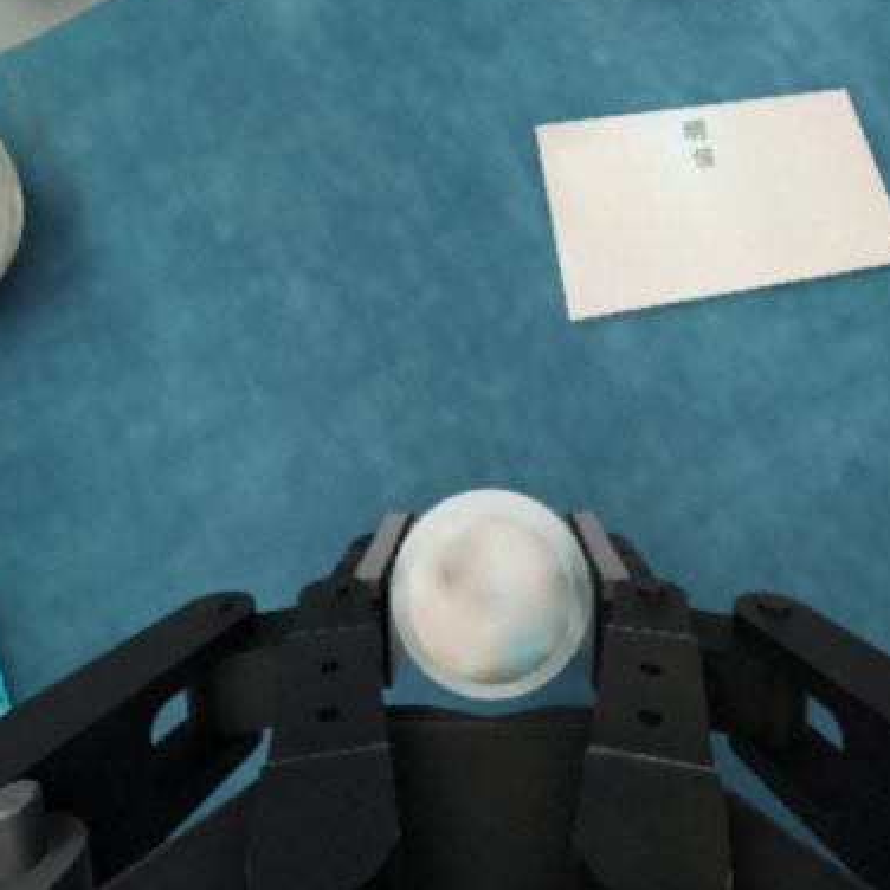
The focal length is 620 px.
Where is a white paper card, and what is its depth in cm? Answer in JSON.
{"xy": [758, 195], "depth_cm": 26.7}
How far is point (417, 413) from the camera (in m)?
0.250
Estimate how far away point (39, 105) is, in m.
0.298
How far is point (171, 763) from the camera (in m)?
0.095
